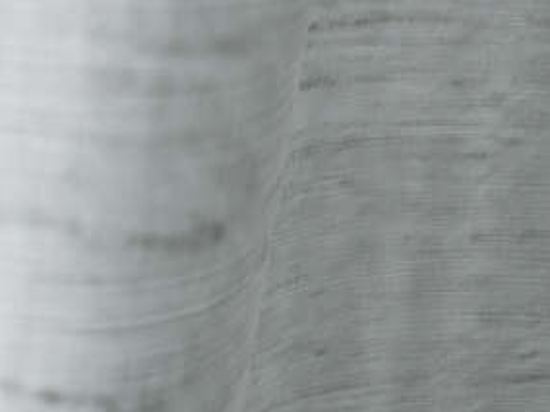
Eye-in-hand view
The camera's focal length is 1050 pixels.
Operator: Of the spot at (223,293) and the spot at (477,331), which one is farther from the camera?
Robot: the spot at (477,331)
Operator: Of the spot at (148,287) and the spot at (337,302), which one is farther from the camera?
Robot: the spot at (337,302)
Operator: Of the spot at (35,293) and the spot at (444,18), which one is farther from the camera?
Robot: the spot at (444,18)
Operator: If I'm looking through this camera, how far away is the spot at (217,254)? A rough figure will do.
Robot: about 0.07 meters
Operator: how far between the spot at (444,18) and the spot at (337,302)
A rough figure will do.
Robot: about 0.06 meters
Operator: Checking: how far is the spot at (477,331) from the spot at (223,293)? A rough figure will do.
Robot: about 0.17 meters
